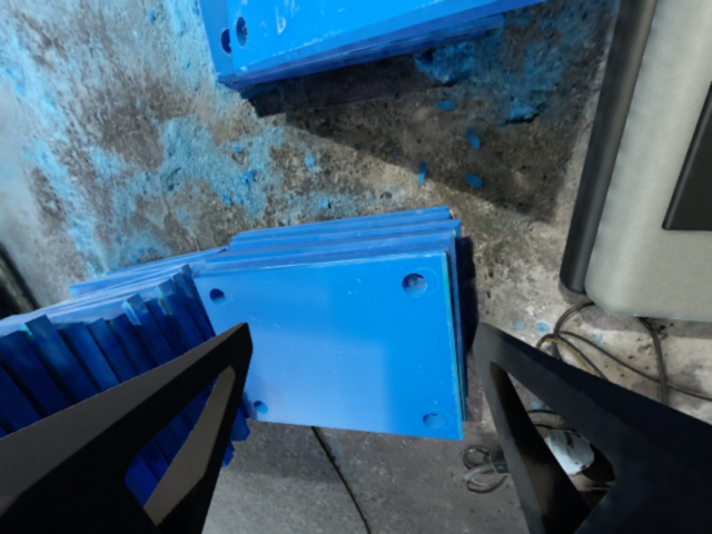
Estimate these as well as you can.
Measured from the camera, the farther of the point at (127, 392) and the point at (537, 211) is the point at (537, 211).
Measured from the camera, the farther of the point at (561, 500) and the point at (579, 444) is the point at (579, 444).
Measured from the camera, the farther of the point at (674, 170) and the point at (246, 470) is the point at (246, 470).
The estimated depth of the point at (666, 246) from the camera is 36.1 cm.
